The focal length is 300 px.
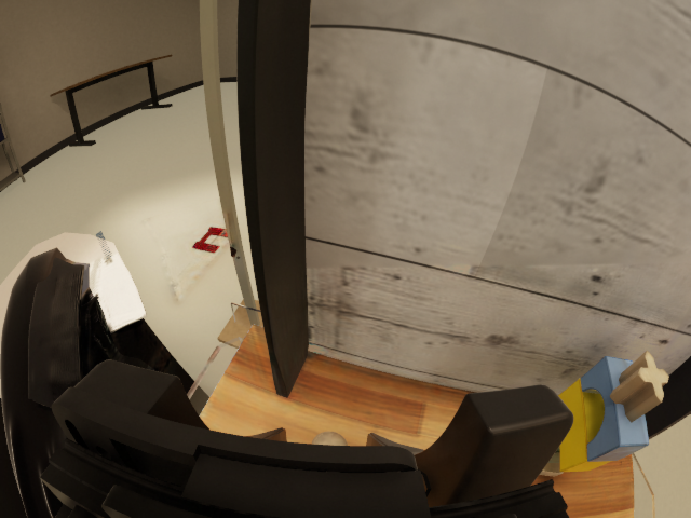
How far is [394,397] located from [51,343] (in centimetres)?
37.0

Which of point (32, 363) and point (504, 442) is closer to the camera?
point (504, 442)

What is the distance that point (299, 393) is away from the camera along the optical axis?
21.5cm

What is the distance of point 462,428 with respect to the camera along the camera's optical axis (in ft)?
0.15

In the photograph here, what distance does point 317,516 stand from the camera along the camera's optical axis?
0.080ft

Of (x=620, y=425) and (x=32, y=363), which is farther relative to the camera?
(x=32, y=363)

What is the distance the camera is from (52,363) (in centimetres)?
19.5

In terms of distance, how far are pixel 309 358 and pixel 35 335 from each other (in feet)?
1.12

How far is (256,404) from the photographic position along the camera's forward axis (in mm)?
204

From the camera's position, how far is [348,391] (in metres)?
0.22

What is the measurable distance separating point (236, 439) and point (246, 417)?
0.20 meters

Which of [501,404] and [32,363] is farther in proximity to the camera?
[32,363]

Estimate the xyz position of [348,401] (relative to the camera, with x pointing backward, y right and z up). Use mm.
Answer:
(-212, 2, -109)

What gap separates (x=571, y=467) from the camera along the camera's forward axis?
117mm

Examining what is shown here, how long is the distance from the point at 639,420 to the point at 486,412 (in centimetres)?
16.9

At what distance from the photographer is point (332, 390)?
0.22 metres

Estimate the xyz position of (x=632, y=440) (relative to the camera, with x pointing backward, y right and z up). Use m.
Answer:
(-0.086, 0.154, -0.098)
